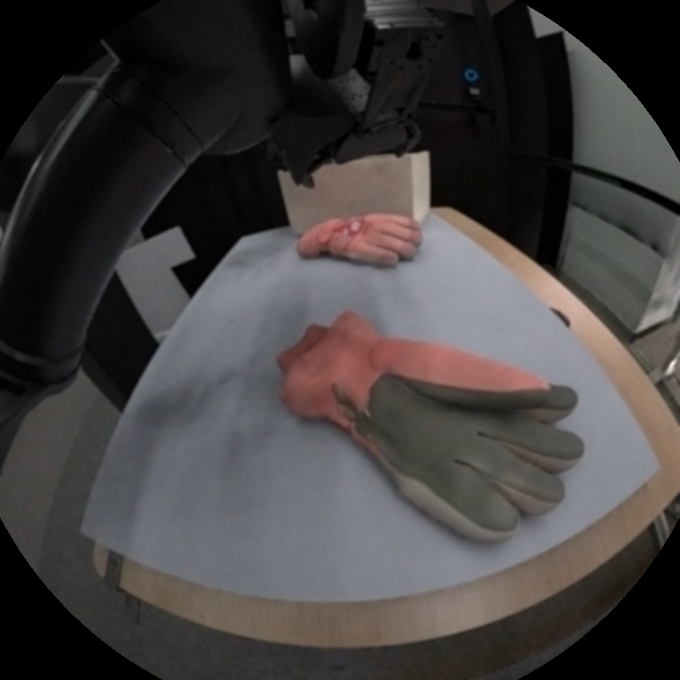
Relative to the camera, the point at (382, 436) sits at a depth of 14.2 cm.
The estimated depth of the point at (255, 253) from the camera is 51.7 cm.
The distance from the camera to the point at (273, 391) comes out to 21.9 cm.
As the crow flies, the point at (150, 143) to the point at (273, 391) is 19.8 cm.
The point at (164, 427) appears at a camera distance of 20.2 cm.
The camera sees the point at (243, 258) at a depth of 50.8 cm.
